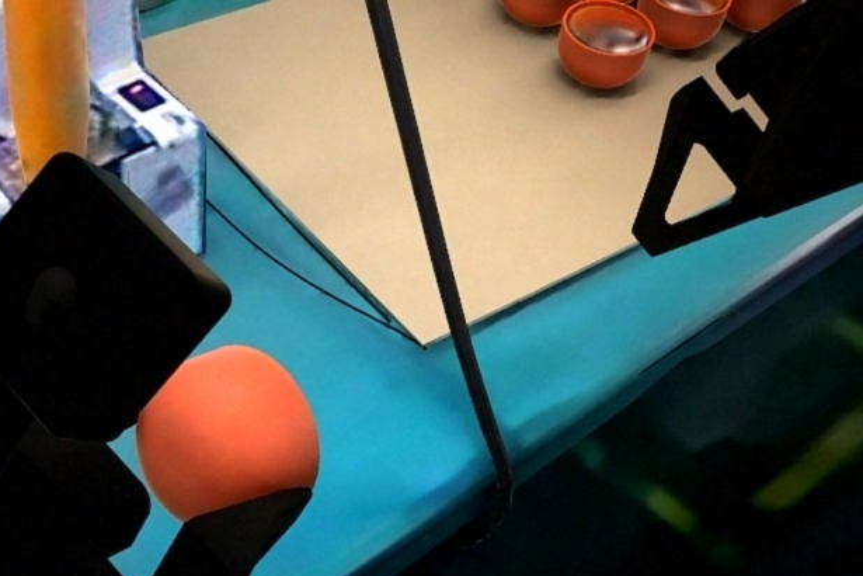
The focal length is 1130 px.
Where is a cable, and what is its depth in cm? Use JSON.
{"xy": [392, 45], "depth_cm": 37.8}
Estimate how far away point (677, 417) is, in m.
1.542
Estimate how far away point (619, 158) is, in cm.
66.4
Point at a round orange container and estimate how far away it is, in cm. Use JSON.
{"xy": [588, 30], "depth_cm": 68.4}
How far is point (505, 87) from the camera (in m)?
0.699
